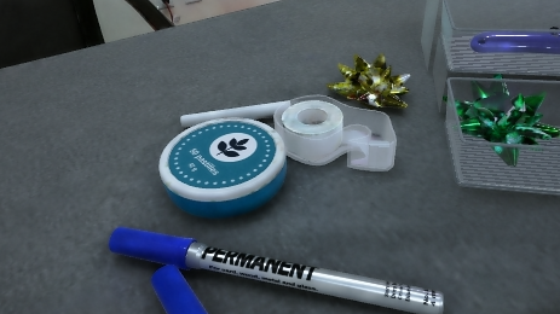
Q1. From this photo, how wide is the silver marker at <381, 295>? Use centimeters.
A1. 1.1

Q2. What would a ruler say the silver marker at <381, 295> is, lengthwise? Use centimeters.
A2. 12.0

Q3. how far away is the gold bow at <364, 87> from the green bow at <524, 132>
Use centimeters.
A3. 12.0

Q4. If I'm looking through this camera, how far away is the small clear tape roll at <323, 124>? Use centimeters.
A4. 26.5

